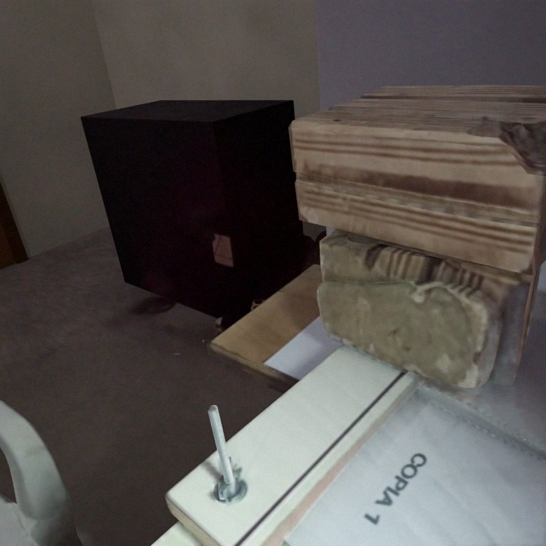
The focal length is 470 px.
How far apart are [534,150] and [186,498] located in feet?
0.942

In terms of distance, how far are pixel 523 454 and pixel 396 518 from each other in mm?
107

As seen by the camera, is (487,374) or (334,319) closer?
(487,374)

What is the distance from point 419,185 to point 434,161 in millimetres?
20

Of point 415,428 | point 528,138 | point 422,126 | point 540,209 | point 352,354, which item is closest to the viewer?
point 540,209

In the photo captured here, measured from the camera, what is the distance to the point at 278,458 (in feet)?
0.971

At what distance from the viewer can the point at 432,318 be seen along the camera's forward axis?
31.8 centimetres

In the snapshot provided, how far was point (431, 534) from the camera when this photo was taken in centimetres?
25.4

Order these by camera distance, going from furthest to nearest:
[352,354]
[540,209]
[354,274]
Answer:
[352,354]
[354,274]
[540,209]

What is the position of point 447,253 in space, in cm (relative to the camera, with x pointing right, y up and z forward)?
(11.6, 1.3, 31.2)

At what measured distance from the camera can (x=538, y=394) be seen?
34.5 centimetres

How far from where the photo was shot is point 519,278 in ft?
0.961

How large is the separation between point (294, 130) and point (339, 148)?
0.150ft

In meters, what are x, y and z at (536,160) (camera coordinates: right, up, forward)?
(0.145, 0.062, 0.259)

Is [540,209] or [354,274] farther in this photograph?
[354,274]

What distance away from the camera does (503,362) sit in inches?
12.78

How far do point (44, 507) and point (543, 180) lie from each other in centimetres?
89.0

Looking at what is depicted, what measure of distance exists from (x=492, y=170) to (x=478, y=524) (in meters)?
0.196

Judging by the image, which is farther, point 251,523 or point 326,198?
point 326,198

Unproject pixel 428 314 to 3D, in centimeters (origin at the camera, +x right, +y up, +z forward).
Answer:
(10.6, -2.8, 31.9)

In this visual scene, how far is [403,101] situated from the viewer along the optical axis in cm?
37.5

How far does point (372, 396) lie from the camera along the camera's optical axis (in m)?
0.337

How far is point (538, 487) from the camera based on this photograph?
0.934ft
